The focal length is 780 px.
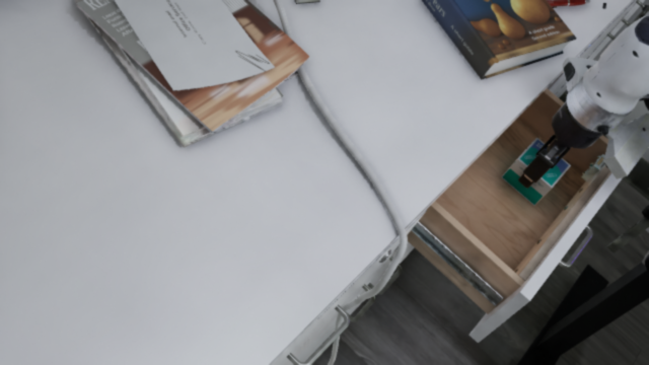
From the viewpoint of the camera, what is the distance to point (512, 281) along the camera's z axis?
44.36 inches

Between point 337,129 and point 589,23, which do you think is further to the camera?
point 589,23

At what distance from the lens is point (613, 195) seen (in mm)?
2439

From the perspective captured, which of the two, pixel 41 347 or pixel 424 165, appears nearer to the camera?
pixel 41 347

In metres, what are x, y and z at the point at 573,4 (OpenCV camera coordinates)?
(0.442, -0.316, 1.390)

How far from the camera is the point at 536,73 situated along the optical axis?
4.165ft

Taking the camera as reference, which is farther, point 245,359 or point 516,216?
point 516,216

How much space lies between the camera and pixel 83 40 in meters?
1.02

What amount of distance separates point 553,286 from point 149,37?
4.967ft

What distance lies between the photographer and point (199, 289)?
88.2 centimetres

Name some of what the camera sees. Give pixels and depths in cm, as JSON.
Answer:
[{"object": "booklet", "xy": [130, 69], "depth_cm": 100.5}, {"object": "white envelope", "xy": [172, 43], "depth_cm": 102.7}, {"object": "magazine", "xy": [226, 99], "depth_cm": 100.7}, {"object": "power cable", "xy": [400, 254], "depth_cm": 99.9}]

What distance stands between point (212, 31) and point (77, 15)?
0.18 metres

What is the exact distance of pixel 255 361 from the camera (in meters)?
0.86

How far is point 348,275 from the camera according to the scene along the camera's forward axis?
95.3 centimetres

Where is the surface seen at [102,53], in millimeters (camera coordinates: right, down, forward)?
(-288, -168, 1019)

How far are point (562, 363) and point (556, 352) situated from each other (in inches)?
6.01

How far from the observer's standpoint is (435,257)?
1208mm

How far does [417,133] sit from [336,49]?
17.6cm
